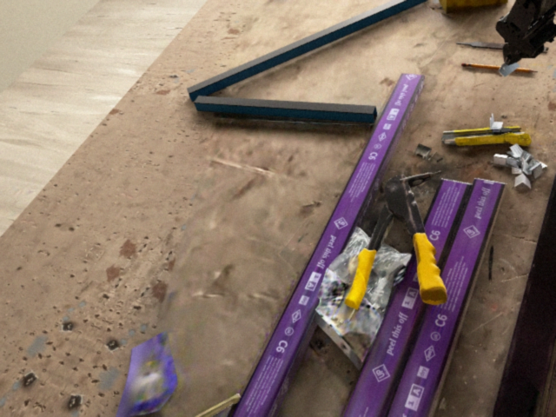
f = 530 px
[request] If I'm looking through this camera, how far away is the purple metal profiles at pixel x=427, y=382? Reply in plain English.
[reply] That's 28.1 in.
[request] If I'm looking through this camera, how far away is the yellow utility knife at pixel x=498, y=136? Reply in plain English.
[reply] That's 38.4 in.
[request] If I'm looking through this camera, how far away is the spot at x=393, y=106? Reply in plain English.
[reply] That's 42.6 in.
[request] If I'm looking through this camera, how far away is the spot at x=526, y=387? Reply in plain English.
[reply] That's 26.7 in.
[request] If I'm looking through this camera, how far away is the spot at x=392, y=248? Reply in plain English.
[reply] That's 34.3 in.
[request] If I'm looking through this camera, how far away is the spot at x=383, y=220? Reply in plain English.
[reply] That's 35.2 in.
